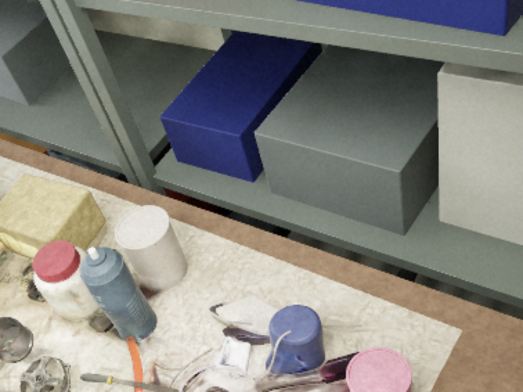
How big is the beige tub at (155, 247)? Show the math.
Actual span: about 15.0 cm
Edges: (133, 209), (172, 287)
Apparent span = sqrt((172 - 133)^2 + (287 - 209)^2) = 87 px
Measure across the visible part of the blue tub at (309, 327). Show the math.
Actual span: about 10.5 cm
Edges: (295, 304), (295, 373)
Apparent span = 373 - 304 = 69 px
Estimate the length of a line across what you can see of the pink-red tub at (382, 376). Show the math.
Actual span: about 7.6 cm
Edges: (348, 386), (410, 386)
Apparent span = 410 - 348 = 62 px
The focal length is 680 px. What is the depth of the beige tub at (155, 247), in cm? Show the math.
Depth = focal length * actual span / apparent span = 680 * 15.0 / 87 = 117.2 cm
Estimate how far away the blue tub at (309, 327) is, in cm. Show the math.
Depth = focal length * actual span / apparent span = 680 * 10.5 / 69 = 103.5 cm
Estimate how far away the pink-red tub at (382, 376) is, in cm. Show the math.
Depth = focal length * actual span / apparent span = 680 * 7.6 / 62 = 83.4 cm
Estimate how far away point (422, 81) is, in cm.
112.0
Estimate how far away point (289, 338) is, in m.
0.943
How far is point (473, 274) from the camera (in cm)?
104.3
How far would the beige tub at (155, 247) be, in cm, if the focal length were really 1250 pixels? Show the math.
Depth = focal length * actual span / apparent span = 1250 * 15.0 / 87 = 215.5 cm
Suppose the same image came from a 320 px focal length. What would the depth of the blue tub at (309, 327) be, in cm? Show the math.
Depth = focal length * actual span / apparent span = 320 * 10.5 / 69 = 48.7 cm
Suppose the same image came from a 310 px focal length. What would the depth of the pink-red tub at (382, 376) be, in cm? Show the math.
Depth = focal length * actual span / apparent span = 310 * 7.6 / 62 = 38.0 cm
